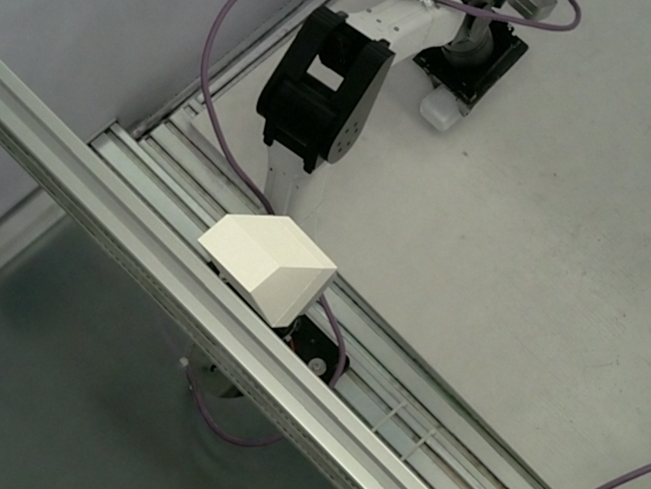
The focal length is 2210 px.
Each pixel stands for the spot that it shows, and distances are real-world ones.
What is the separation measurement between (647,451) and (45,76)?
77.6cm

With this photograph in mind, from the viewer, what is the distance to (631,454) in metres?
2.41

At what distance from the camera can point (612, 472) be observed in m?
2.40

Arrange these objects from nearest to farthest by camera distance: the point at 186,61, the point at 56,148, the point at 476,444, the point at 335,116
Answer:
the point at 56,148, the point at 335,116, the point at 476,444, the point at 186,61

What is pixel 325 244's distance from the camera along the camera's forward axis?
252.1 centimetres

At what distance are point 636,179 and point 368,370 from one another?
38.4 cm

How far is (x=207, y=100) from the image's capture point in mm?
2149

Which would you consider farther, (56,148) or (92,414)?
(92,414)

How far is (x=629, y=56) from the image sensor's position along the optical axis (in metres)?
2.61

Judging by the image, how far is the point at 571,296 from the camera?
2487mm

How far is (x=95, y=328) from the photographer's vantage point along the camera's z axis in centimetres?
249.0

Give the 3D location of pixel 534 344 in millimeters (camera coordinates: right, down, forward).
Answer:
(234, 111, 2465)

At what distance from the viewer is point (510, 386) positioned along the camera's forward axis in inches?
96.32

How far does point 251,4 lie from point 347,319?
423 millimetres

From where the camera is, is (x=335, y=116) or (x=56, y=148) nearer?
(x=56, y=148)

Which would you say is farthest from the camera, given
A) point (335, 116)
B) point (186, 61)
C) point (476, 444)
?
point (186, 61)

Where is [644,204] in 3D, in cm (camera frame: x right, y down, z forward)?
(36.6, -4.6, 252.9)

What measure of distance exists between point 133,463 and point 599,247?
1.899 ft

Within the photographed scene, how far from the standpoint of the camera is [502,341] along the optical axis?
97.15 inches

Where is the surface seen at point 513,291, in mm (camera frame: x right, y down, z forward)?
(212, 53, 2491)

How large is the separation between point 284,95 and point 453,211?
1.468 feet

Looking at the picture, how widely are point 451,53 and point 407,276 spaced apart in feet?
0.86
